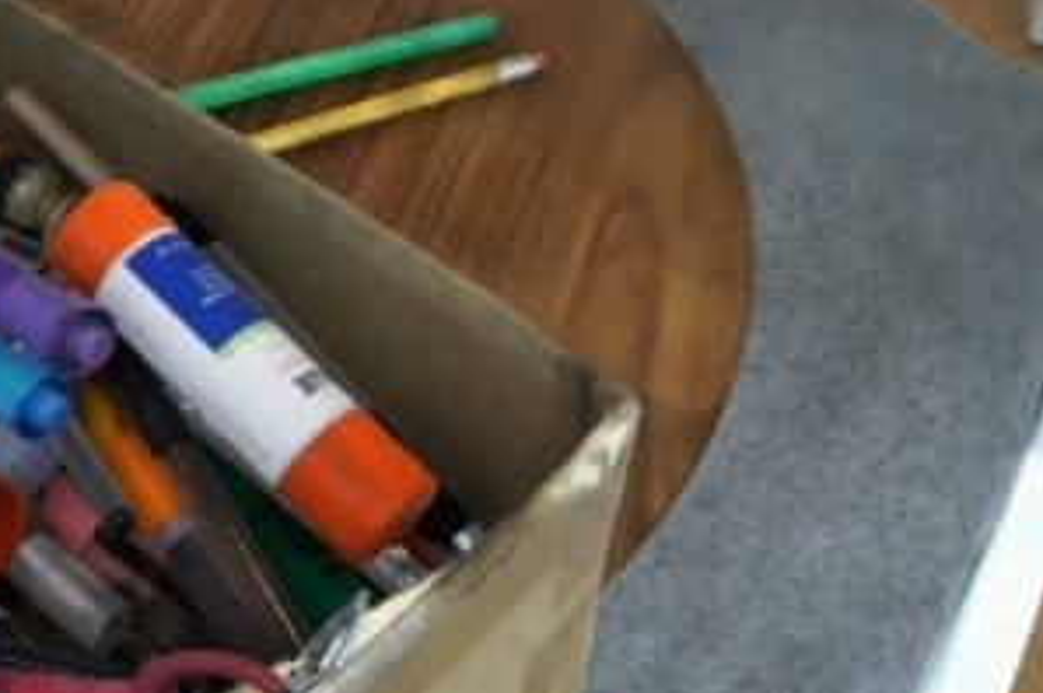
The length of the glue stick near [173, 285] is what in m? Reply in plain English. -> It's about 0.077 m long.
Does the glue stick near [173, 285] fit in 0.01 m of space side to side? -> No.
Depth reading at the glue stick near [173, 285] in m? Reply in plain English. -> I'd estimate 0.457 m.
